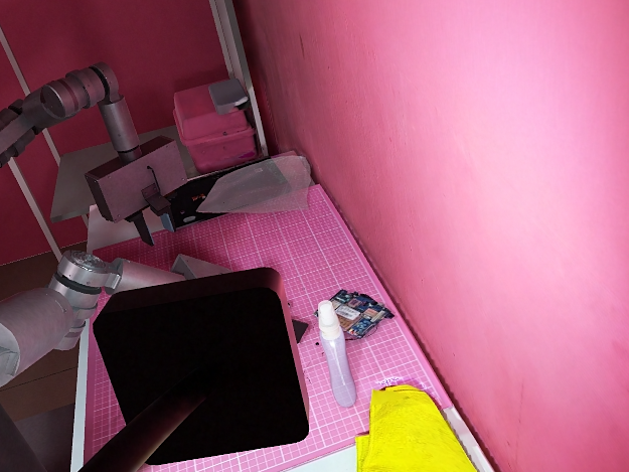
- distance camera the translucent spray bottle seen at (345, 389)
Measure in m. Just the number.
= 0.752
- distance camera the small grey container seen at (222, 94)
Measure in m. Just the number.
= 1.682
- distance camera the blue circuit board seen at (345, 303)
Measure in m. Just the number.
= 0.921
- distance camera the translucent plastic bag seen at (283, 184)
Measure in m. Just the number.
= 1.200
